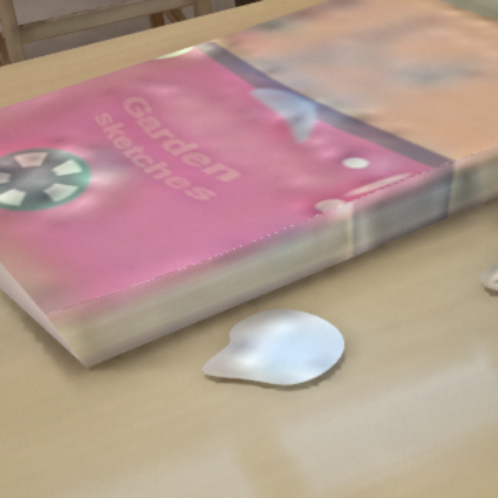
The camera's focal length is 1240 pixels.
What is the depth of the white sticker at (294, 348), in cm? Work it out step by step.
Physical size ~ 3.3 cm
Edge pixels: (230, 340), (341, 354)
Size in the image = sqrt((341 - 230)**2 + (354 - 340)**2) = 112 px
Distance = focal length * physical size / size in the image = 1240 * 3.3 / 112 = 36.5 cm
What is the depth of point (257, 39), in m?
0.500
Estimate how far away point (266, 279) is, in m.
0.369
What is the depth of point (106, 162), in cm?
41.6
